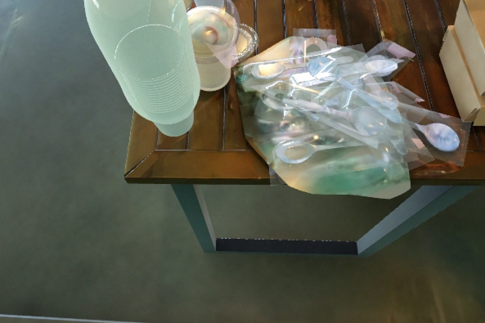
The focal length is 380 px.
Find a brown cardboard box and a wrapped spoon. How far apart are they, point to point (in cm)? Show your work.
Brown cardboard box: pixel (462, 90), depth ≈ 54.3 cm
Wrapped spoon: pixel (308, 97), depth ≈ 54.9 cm
Gap in the image plane ≈ 21.8 cm
Depth gap = 54.9 - 54.3 = 0.6 cm
Distance = sqrt(gap in the image plane^2 + depth gap^2) = sqrt(21.8^2 + 0.6^2) = 21.8 cm
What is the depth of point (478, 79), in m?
0.506
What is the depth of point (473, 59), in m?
0.515
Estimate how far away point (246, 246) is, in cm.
118.8
